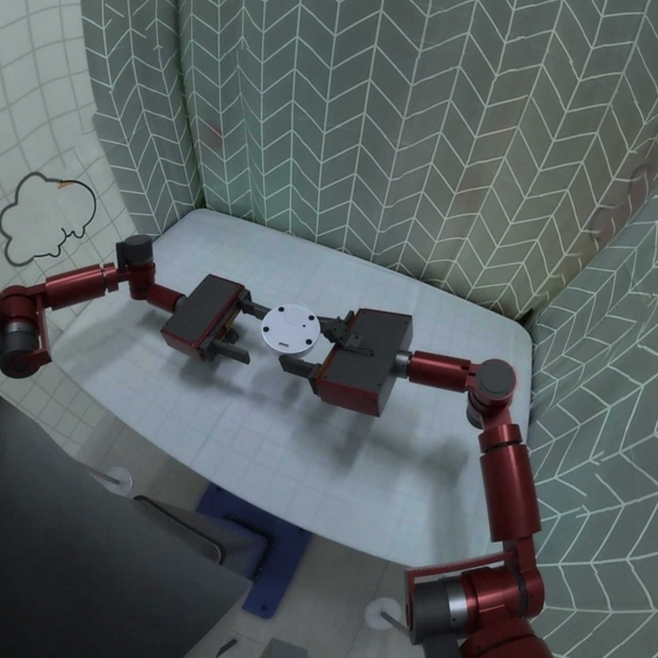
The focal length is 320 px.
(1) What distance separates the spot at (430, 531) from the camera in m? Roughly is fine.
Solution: 0.43 m
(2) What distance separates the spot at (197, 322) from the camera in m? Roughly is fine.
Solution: 0.50 m
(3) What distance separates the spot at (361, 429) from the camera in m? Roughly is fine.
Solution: 0.53 m
